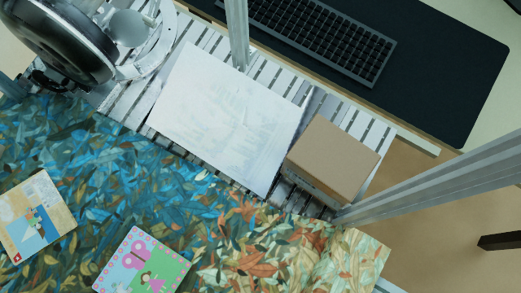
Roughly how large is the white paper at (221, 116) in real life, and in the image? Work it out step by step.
True span ~ 29.6 cm
Edges: (165, 83), (284, 154)
Span in the image = sqrt((284 - 165)**2 + (154 - 83)**2) = 139 px
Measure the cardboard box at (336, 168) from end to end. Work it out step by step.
True span ~ 14.8 cm
Edges: (296, 141), (362, 186)
Span in the image = sqrt((362 - 296)**2 + (186 - 141)**2) = 80 px
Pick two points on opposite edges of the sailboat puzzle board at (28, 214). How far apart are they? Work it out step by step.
True span ~ 14.5 cm
Edges: (12, 188), (47, 245)
Span in the image = sqrt((47 - 12)**2 + (245 - 188)**2) = 67 px
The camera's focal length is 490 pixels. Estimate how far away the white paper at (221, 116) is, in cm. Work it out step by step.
Distance = focal length * true span / span in the image = 490 * 29.6 / 139 = 104.3 cm
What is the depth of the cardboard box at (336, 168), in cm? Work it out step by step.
Distance = focal length * true span / span in the image = 490 * 14.8 / 80 = 90.7 cm
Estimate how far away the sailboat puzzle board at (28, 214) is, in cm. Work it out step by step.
Distance = focal length * true span / span in the image = 490 * 14.5 / 67 = 106.0 cm
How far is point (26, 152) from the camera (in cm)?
104.8
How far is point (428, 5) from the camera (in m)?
1.197
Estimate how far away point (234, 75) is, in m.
1.050
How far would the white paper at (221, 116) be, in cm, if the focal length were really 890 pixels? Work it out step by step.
Distance = focal length * true span / span in the image = 890 * 29.6 / 139 = 189.5 cm
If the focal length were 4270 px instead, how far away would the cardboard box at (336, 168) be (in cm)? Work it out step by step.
Distance = focal length * true span / span in the image = 4270 * 14.8 / 80 = 790.0 cm
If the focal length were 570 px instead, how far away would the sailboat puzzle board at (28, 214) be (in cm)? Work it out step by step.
Distance = focal length * true span / span in the image = 570 * 14.5 / 67 = 123.4 cm
